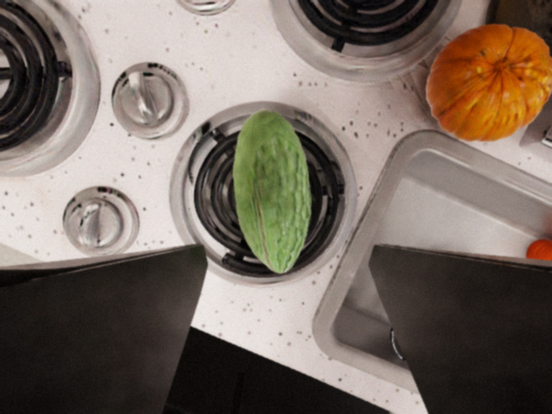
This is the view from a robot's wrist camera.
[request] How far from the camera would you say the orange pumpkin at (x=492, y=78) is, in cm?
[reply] 14.4 centimeters
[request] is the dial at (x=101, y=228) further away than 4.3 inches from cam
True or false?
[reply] true
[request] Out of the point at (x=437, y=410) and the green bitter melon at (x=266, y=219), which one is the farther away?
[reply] the green bitter melon at (x=266, y=219)
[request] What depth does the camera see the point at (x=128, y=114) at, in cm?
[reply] 17.9 centimeters
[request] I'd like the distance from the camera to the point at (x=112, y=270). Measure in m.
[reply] 0.047 meters
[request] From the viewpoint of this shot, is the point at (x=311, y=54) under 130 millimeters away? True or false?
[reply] false
